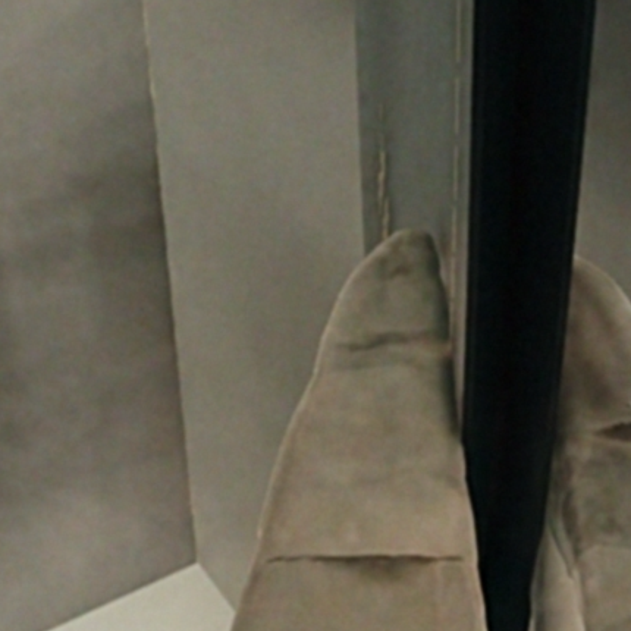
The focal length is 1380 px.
From the lens, the surface at (x=99, y=160) is about 60.7 centimeters away.
The surface at (x=451, y=12) sits 10.4 centimeters from the camera.
The surface at (x=52, y=250) sits 61.9 centimeters from the camera.
